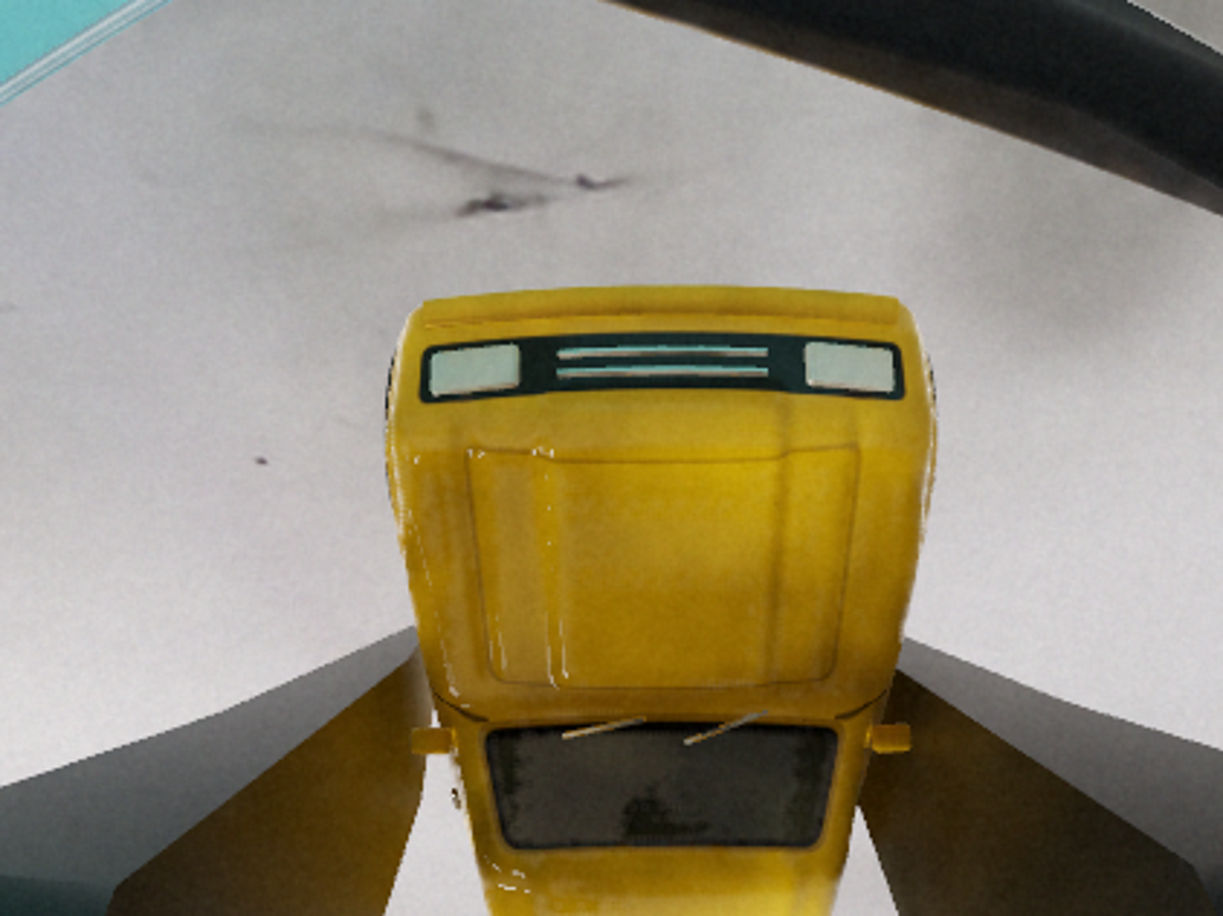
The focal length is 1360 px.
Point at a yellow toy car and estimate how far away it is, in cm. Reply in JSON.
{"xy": [746, 453], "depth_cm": 9.8}
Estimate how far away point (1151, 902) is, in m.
0.07
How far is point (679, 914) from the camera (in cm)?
11.5
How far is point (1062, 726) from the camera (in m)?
0.10
